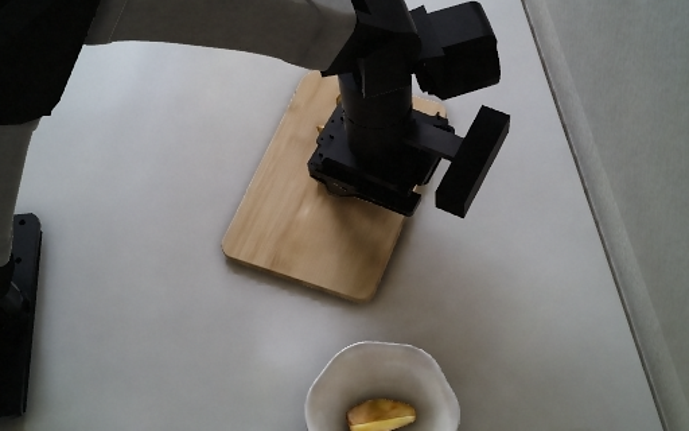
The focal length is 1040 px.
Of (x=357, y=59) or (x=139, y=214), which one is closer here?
(x=357, y=59)

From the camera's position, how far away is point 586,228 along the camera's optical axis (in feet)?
3.12

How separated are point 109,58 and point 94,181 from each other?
0.489 feet

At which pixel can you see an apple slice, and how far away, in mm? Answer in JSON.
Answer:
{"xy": [396, 412], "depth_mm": 862}

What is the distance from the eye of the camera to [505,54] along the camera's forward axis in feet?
3.45

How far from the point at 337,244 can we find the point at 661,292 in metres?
0.30

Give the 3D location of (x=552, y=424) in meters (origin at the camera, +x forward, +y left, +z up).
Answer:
(0.870, -0.174, -0.175)

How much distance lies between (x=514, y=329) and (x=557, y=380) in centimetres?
5.8

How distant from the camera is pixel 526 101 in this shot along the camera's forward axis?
3.352 ft

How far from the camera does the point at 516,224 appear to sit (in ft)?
3.15

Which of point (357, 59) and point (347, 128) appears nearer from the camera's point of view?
point (357, 59)

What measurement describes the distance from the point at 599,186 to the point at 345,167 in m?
0.23

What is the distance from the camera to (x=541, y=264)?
0.94 meters

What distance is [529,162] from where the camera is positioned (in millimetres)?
990

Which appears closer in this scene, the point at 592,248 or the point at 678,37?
the point at 678,37

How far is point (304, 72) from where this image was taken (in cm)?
106.5

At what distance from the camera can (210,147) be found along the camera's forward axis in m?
1.03

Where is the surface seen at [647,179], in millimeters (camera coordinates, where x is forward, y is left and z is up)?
(779, -228, 27)
